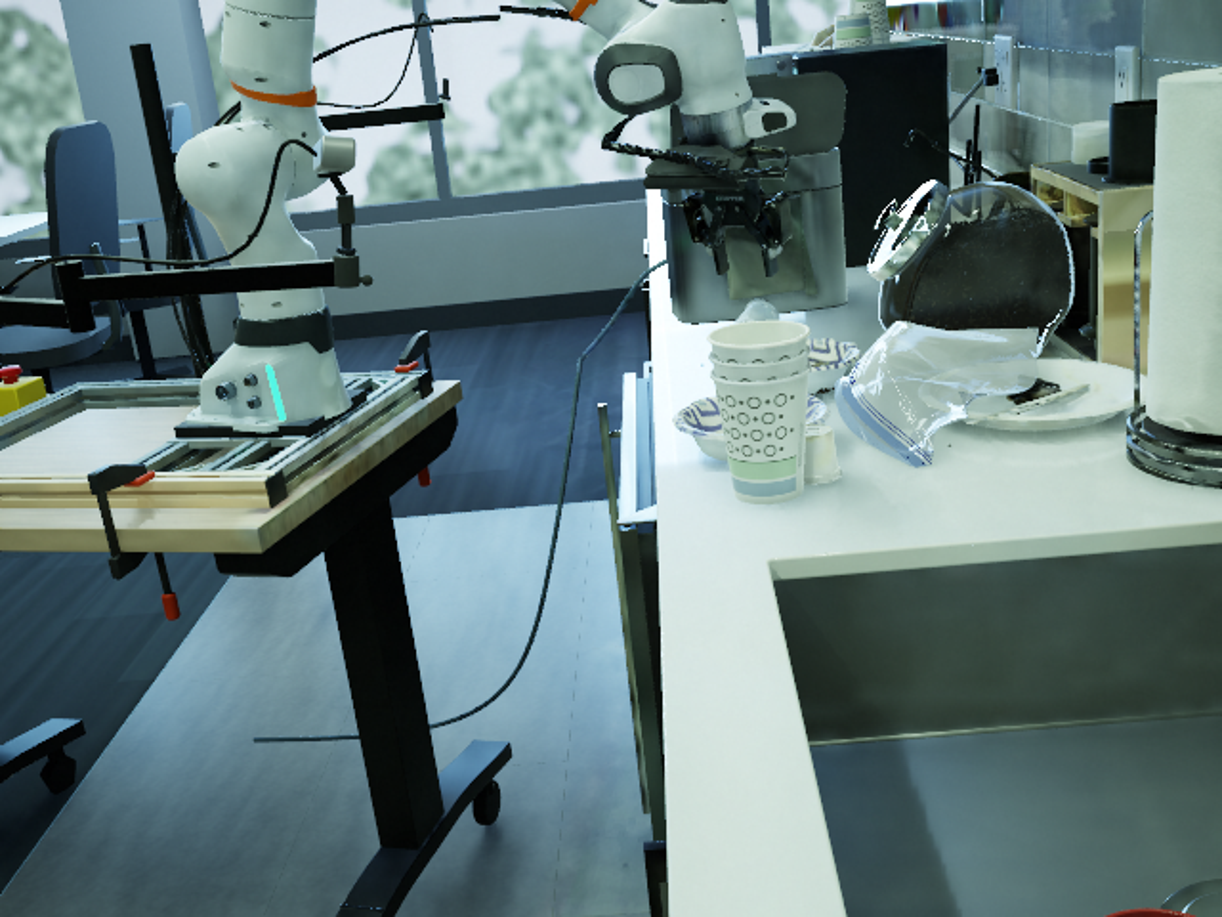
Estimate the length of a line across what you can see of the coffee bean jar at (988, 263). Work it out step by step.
Physical size ≈ 17.8 cm
Edges: (914, 251), (1074, 277)
Size in pixels = √((1074 − 914)² + (277 − 251)²) = 162 px
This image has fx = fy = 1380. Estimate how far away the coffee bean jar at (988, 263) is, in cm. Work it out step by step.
Depth = focal length × physical size / size in pixels = 1380 × 17.8 / 162 = 151.6 cm
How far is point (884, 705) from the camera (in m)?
1.131
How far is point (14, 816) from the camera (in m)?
2.515
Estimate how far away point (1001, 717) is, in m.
1.131
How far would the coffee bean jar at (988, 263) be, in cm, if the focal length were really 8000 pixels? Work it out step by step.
Depth = focal length × physical size / size in pixels = 8000 × 17.8 / 162 = 879.0 cm
